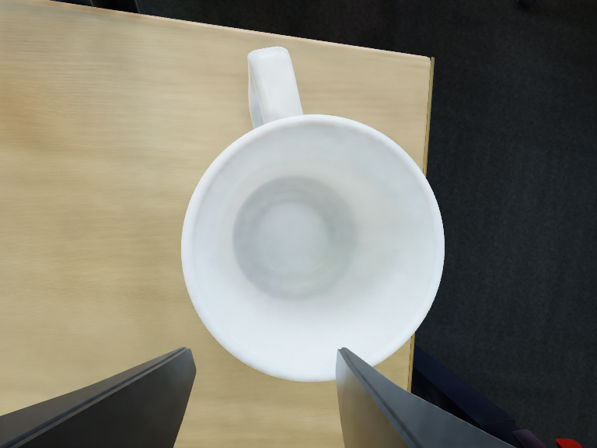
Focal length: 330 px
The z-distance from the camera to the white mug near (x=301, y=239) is 0.200 meters.
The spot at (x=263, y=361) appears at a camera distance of 0.115 meters.
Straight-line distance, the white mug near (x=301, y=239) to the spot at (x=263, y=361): 0.094 meters.
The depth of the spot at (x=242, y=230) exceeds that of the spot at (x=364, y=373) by 0.123 meters.
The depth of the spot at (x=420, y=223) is 0.130 meters.
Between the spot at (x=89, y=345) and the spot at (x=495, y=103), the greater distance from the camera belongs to the spot at (x=495, y=103).
